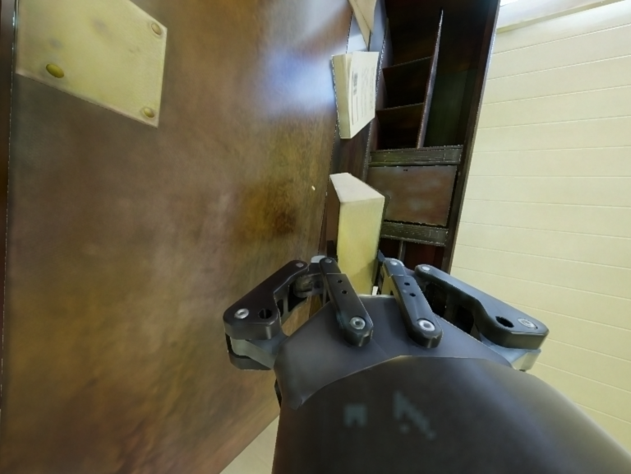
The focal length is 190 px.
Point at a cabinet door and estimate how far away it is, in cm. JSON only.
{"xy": [416, 186], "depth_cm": 52.2}
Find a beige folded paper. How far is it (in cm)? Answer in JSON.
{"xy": [358, 10], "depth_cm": 37.4}
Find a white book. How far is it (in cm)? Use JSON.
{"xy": [359, 106], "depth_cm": 39.9}
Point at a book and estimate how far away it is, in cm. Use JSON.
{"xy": [361, 234], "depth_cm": 13.3}
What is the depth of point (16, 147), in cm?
11.3
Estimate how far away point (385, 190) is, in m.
0.559
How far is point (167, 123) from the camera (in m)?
0.167
